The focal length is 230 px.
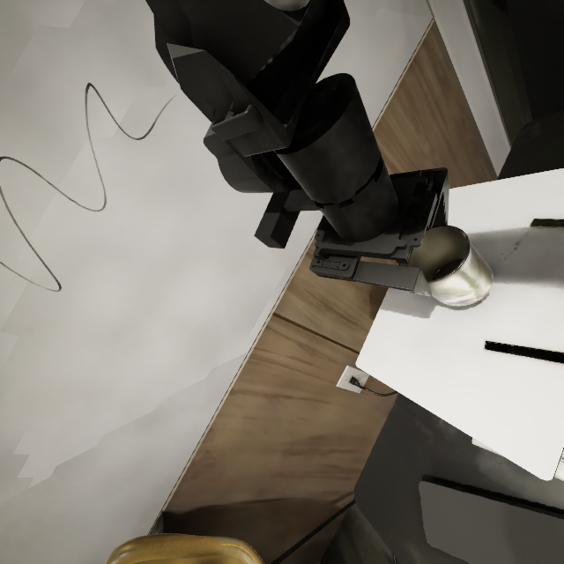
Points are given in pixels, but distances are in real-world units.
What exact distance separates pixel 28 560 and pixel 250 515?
55.1 cm

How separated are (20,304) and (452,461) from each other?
66.2cm

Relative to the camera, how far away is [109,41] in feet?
1.198

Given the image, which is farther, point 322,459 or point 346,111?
point 322,459

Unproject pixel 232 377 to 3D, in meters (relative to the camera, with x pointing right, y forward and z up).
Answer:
(-0.131, 0.617, -0.252)

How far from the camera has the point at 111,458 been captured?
0.520m

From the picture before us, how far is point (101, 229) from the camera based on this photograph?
416 mm

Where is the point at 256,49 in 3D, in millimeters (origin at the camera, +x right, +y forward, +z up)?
(-9, 82, 81)

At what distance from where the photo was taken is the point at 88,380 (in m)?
0.462

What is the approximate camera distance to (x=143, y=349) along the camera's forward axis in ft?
1.629

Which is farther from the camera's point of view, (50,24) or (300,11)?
(50,24)

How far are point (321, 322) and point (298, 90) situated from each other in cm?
65.4

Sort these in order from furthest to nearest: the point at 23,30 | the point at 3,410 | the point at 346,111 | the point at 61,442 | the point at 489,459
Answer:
the point at 61,442
the point at 3,410
the point at 23,30
the point at 489,459
the point at 346,111

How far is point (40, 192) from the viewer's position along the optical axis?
369mm

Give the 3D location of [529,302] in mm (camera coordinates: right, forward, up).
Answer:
(244, 231, -20)

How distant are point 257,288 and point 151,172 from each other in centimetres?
32.4

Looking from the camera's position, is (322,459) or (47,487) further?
(322,459)

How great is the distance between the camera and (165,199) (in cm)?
45.0

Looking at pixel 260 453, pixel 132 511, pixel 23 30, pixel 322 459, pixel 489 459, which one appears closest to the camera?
pixel 489 459

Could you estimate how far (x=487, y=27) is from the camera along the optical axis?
0.796 meters

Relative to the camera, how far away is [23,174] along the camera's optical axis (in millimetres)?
356

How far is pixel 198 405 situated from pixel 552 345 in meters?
0.643

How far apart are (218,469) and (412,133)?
1.147 metres
